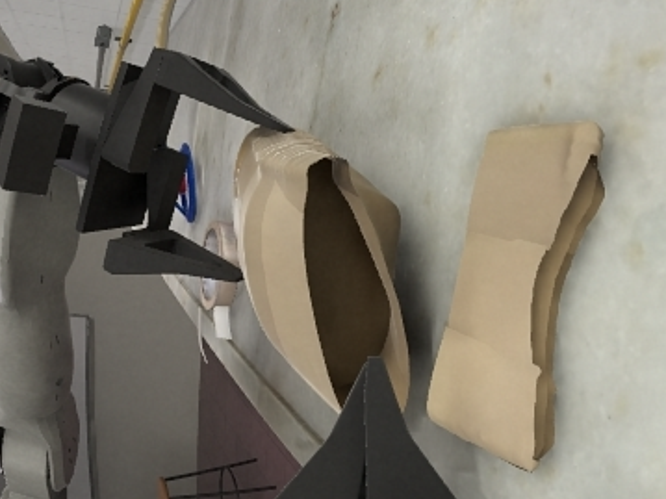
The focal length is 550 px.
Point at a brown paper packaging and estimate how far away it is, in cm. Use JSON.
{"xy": [345, 269], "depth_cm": 25.0}
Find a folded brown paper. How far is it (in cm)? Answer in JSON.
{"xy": [488, 321], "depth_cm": 20.3}
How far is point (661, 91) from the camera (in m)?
0.166
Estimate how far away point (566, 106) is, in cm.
20.2
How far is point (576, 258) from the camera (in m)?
0.191
